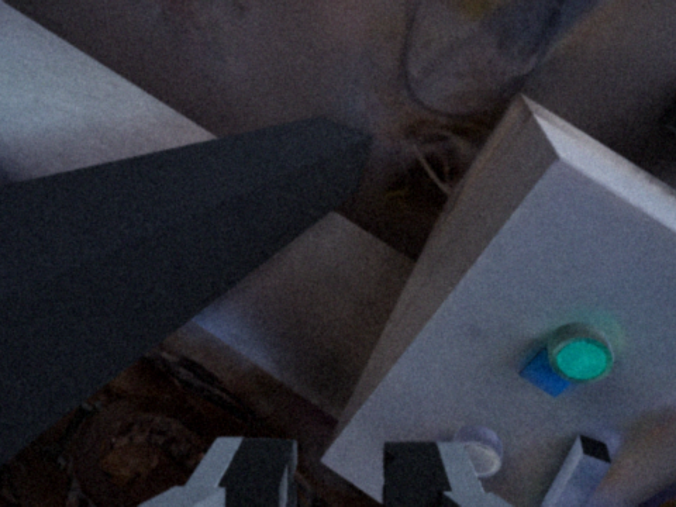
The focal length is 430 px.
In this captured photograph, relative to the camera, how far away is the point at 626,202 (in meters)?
0.181

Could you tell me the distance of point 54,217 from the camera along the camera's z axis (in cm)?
37.5

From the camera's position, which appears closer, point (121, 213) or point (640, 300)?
point (640, 300)

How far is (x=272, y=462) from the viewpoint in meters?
0.072

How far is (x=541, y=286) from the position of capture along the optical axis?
8.19 inches

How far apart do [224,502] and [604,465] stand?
0.745ft

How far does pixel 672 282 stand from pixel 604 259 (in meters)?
0.030

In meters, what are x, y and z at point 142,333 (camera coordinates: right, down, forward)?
(-0.190, 0.078, 0.434)

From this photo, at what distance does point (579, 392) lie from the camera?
221mm

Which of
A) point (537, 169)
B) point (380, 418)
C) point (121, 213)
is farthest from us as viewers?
point (121, 213)

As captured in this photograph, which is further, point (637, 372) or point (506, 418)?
point (506, 418)

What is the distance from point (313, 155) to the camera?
72.4 centimetres

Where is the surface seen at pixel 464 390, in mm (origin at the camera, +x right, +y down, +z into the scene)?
(74, 80, 246)

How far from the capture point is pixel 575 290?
0.203 meters

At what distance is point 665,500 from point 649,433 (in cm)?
4.0

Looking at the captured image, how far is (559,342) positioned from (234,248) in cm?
42.3

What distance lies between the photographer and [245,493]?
6.6cm
